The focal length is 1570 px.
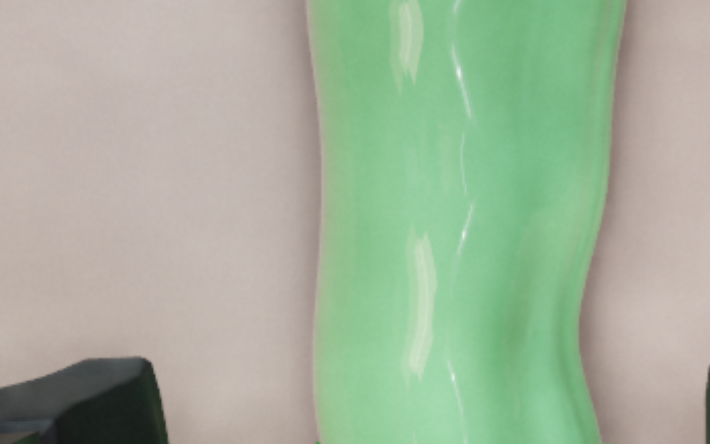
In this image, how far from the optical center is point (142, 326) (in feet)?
0.533

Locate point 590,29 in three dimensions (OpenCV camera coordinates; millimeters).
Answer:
(22, -18, 144)

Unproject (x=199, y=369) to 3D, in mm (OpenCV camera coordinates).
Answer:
(-16, 15, 163)

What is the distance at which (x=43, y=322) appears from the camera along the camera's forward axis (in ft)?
0.535

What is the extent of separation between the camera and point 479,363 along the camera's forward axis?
0.479ft

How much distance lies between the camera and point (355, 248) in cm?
14.6

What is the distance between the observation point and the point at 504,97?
0.463 feet

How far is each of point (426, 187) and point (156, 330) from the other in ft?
0.122

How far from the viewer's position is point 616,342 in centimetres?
16.0

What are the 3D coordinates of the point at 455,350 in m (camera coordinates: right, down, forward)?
(0.009, 0.012, 0.145)

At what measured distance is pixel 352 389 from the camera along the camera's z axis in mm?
150

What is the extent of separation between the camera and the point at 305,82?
0.156 metres

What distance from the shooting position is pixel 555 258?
149 millimetres

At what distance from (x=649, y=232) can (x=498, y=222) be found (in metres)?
0.022

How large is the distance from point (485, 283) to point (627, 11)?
3.2 centimetres

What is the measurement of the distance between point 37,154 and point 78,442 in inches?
2.16
